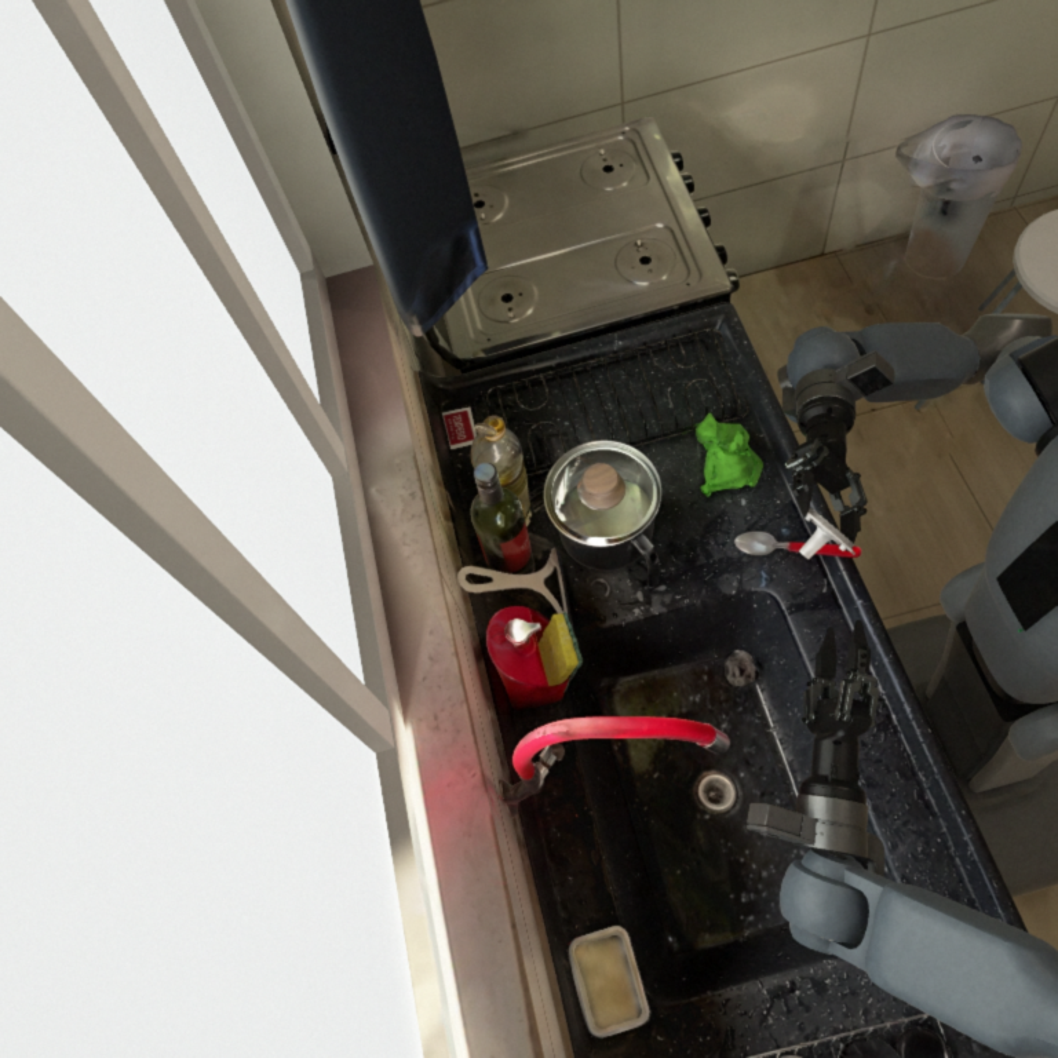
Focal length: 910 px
Prompt: So how far is the squeegee at x=502, y=579 from the glass pot lid at x=627, y=493?
Options: 0.22 m | 0.14 m | 0.08 m
Response: 0.22 m

Prompt: What is the width of the glass pot lid at x=627, y=493?
Options: 0.09 m | 0.17 m | 0.05 m
Response: 0.17 m

Prompt: What's the camera depth reading for the squeegee at x=502, y=579?
Options: 2.22 m | 1.33 m
Response: 1.33 m

Prompt: As seen in the photo, which lies farther from the camera: the red flexible tap at x=638, y=725 or the glass pot lid at x=627, y=493?
Options: the red flexible tap | the glass pot lid
Response: the glass pot lid

